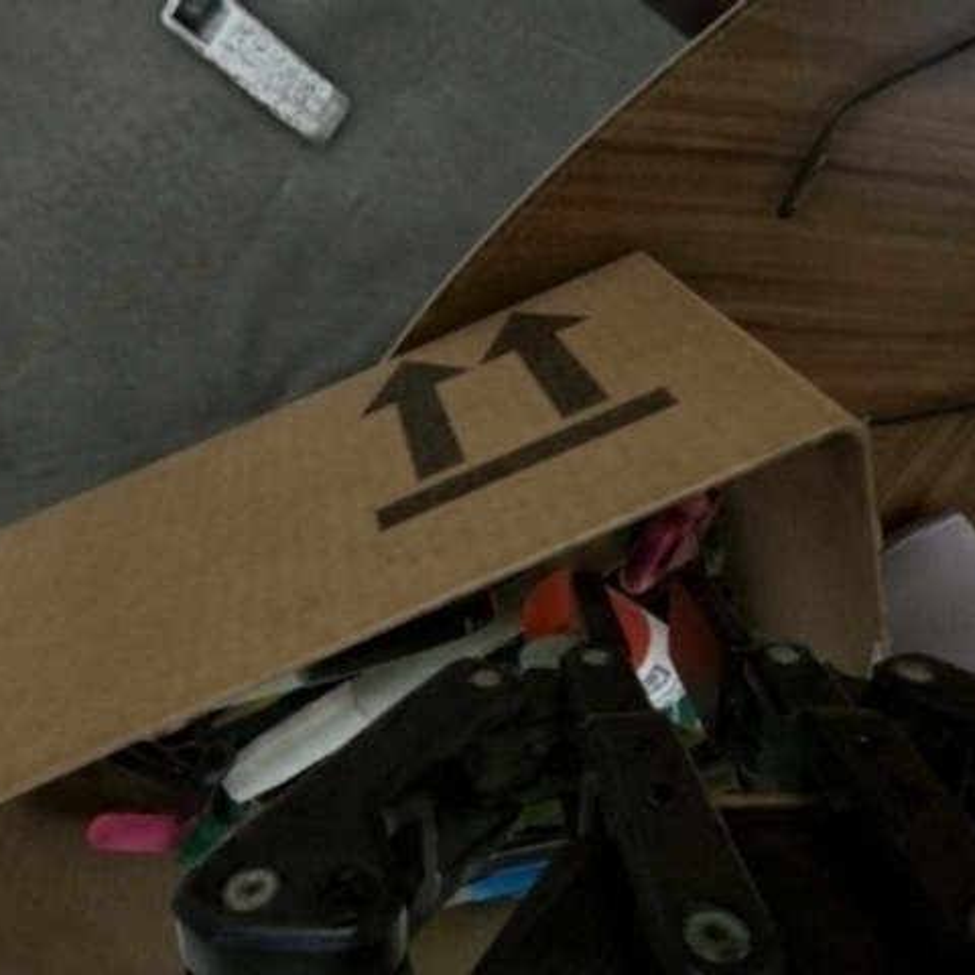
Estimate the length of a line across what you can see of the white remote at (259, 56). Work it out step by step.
Physical size ≈ 4.6 cm
Edge pixels: (237, 84), (276, 36)
Apparent size = √((276 − 237)² + (84 − 36)²) = 62 px
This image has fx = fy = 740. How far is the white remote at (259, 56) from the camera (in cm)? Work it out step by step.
Distance from the camera = focal length × physical size ÷ apparent size = 740 × 4.6 ÷ 62 = 54.9 cm
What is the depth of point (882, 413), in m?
0.285
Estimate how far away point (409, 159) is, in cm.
63.3
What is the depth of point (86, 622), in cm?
16.5
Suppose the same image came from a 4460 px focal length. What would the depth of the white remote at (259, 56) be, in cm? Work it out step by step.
Distance from the camera = focal length × physical size ÷ apparent size = 4460 × 4.6 ÷ 62 = 330.9 cm
